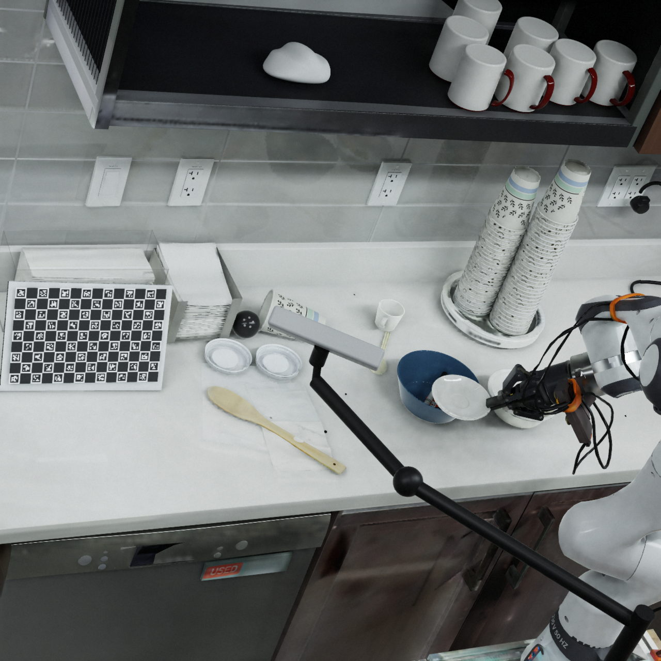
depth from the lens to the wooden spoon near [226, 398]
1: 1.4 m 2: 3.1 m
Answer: 2: 3.1 m
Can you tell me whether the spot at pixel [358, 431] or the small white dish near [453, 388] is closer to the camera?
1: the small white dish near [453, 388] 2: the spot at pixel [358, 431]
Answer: 2: the spot at pixel [358, 431]
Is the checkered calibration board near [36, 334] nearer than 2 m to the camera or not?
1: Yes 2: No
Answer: 2: No
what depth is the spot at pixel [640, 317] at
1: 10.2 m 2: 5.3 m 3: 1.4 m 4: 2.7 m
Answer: 4: 2.7 m
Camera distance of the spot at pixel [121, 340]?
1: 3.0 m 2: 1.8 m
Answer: 1: 3.0 m
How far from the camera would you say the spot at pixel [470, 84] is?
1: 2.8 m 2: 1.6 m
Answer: 1: 2.8 m
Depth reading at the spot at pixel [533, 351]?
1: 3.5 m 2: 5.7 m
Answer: 1: 3.5 m
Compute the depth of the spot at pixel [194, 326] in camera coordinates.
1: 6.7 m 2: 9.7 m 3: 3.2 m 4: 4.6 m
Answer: 3: 3.2 m
